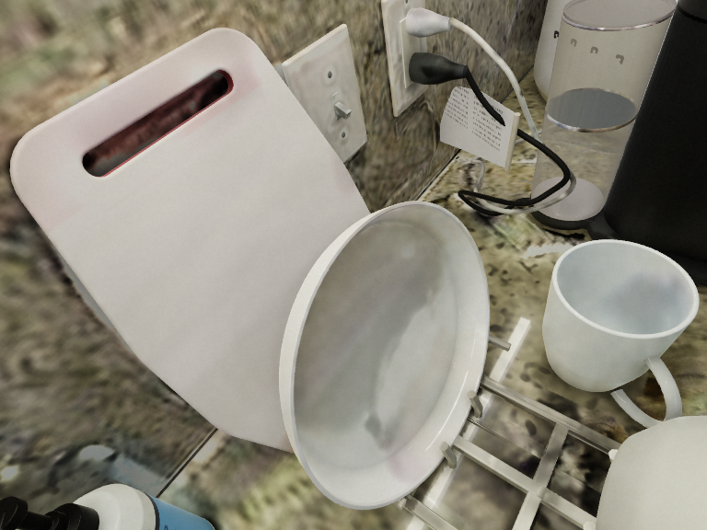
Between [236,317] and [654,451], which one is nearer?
[654,451]

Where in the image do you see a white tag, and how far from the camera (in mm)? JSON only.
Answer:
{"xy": [461, 116], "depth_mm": 494}

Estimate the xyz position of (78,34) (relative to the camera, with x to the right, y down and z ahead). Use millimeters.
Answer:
(-140, -118, 206)

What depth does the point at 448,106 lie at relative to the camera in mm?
512

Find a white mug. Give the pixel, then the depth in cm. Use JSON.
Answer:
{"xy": [619, 319], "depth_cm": 36.4}

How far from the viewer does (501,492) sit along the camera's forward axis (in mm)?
318

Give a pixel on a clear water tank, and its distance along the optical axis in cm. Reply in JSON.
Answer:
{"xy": [598, 108], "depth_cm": 36.7}

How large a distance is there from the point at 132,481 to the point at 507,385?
0.338 m

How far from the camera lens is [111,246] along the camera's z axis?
0.229 metres

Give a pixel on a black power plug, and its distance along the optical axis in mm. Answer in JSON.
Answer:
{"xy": [424, 67], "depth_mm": 418}

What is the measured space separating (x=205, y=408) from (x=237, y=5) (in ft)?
0.904

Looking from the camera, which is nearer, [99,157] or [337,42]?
[99,157]

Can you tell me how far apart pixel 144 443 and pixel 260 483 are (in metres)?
0.104

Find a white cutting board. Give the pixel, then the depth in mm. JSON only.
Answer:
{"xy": [186, 258], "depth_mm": 260}

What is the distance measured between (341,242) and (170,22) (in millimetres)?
166

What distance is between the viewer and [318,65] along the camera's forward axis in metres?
0.333

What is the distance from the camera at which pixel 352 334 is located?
0.275 m

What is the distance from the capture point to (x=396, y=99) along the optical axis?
17.34 inches

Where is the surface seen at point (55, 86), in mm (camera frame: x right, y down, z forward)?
(-152, -91, 206)

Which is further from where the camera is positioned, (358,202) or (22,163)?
(358,202)

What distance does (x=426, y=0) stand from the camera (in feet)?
1.415

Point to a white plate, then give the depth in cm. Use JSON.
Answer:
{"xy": [344, 371], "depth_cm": 27.4}

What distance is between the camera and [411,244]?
310mm
